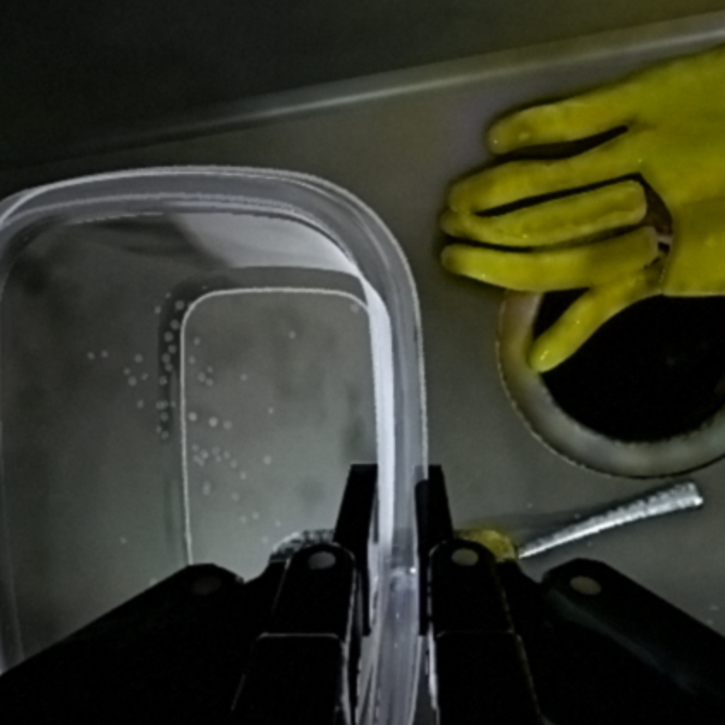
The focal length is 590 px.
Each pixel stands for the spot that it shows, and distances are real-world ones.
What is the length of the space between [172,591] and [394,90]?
0.227 m

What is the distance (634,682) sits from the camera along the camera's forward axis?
0.087 metres

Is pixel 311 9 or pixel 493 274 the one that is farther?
pixel 493 274

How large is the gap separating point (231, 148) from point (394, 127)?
7.5cm

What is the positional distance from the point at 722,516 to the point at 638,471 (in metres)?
0.040

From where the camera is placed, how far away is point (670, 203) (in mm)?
225

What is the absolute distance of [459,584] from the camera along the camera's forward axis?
0.089 m

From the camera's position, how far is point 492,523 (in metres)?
0.262

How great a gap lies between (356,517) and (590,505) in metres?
0.174

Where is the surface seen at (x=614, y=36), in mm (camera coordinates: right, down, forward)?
(98, -125, 230)

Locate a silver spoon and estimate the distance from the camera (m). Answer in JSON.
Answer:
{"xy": [679, 495], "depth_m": 0.238}

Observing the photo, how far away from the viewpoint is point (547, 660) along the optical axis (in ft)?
0.288

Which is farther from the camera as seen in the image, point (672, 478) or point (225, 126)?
point (225, 126)

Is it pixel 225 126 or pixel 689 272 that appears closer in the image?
pixel 689 272

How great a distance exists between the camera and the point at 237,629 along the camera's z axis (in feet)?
0.300

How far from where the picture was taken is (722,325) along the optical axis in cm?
26.7

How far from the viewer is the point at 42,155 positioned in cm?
30.2

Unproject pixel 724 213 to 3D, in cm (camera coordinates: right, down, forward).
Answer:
(13.8, -5.6, 21.7)
